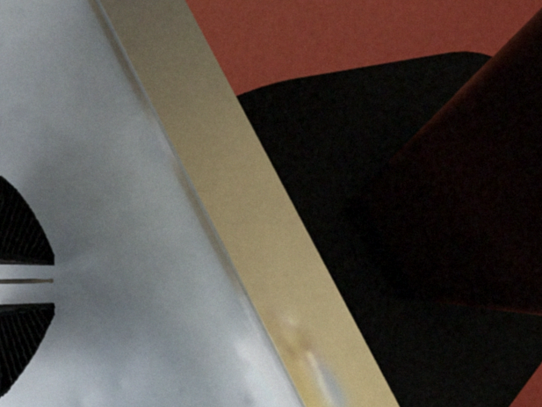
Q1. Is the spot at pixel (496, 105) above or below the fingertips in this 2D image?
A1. In the 2D image, the spot at pixel (496, 105) is above the fingertips.

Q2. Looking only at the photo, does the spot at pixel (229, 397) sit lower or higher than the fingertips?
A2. In the photo, the spot at pixel (229, 397) appears lower than the fingertips.

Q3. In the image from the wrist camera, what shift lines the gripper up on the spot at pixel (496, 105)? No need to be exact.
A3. The gripper is lined up with the spot at pixel (496, 105) once it moves 20 cm to the right and 8 cm up.

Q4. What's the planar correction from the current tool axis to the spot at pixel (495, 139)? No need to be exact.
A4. In the plane normal to the approach direction, the tool must move to align with the spot at pixel (495, 139) by 21 cm to the right and 7 cm up.

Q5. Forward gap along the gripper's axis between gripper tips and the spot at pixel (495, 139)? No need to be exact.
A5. Moving straight along its axis, the tool tip reaches the level of the spot at pixel (495, 139) after 7 cm.

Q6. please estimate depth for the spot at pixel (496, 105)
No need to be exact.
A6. In this image, the depth of the spot at pixel (496, 105) is roughly 23 cm.

